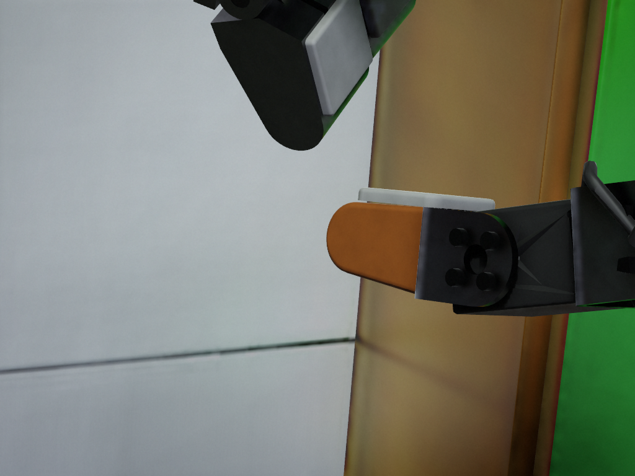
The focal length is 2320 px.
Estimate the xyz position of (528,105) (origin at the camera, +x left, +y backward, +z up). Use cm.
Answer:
(-8.2, -90.3, 5.2)

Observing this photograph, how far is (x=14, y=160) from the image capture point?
102.0 centimetres

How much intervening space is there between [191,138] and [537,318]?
20.4cm

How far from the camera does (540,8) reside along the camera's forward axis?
0.885 m

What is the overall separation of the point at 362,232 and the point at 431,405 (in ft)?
1.700

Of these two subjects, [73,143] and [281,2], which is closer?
[281,2]

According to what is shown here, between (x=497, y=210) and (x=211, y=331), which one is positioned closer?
(x=497, y=210)

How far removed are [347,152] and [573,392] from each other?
0.203 metres

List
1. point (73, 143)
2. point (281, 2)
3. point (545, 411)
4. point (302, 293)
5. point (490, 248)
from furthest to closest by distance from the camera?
1. point (302, 293)
2. point (73, 143)
3. point (545, 411)
4. point (281, 2)
5. point (490, 248)

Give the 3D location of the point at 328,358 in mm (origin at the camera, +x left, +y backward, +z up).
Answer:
(-5, -1114, -58)

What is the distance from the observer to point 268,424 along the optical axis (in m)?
1.118

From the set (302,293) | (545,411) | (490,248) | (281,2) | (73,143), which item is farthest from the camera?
(302,293)

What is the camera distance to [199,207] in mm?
1059

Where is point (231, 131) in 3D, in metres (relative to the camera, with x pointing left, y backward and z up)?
(0.039, -1.048, 0.048)

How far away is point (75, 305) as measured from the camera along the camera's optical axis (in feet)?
3.475

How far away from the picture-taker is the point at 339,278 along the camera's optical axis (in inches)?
43.22

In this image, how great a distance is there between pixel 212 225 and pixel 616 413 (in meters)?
0.229

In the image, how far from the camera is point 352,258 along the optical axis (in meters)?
0.515

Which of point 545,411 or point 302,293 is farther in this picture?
point 302,293

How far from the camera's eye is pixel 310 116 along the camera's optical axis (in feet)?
1.781

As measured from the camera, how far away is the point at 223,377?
1.099 meters

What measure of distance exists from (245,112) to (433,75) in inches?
3.83

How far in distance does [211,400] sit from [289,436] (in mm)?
47
